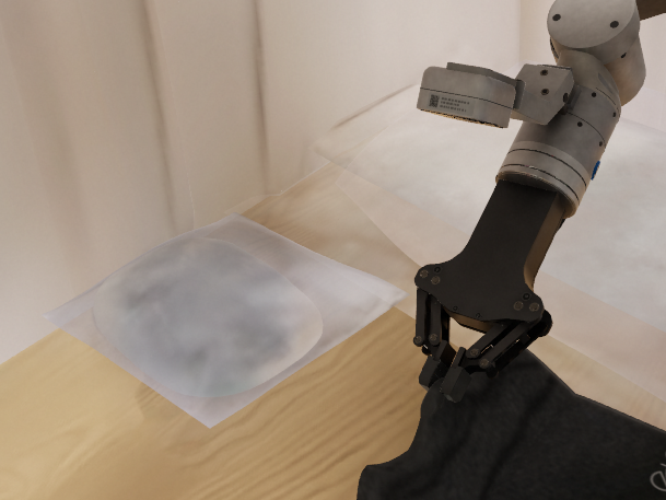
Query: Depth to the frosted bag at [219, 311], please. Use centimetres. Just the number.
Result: 71.1
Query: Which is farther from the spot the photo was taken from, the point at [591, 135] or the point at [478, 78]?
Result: point at [591, 135]
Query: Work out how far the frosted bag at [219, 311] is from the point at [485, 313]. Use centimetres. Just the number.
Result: 23.7
